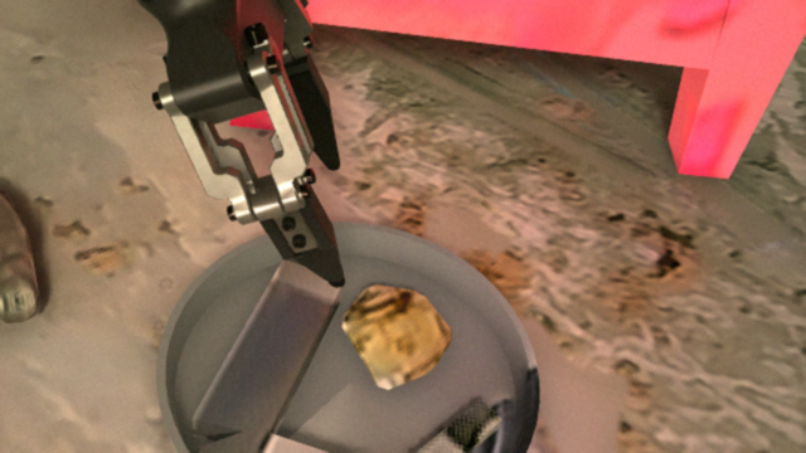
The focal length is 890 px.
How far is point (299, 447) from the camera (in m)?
0.383
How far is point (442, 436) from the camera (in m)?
0.403
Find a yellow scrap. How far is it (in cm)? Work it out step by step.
Position in the image: (377, 327)
Edges: (358, 353), (434, 308)
Span in the image = √((434 - 358)² + (353 - 308)²) = 88 px
Actual span ≈ 4.6 cm
Depth = focal length · actual span / span in the image = 890 · 4.6 / 88 = 46.5 cm
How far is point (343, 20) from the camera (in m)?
0.489
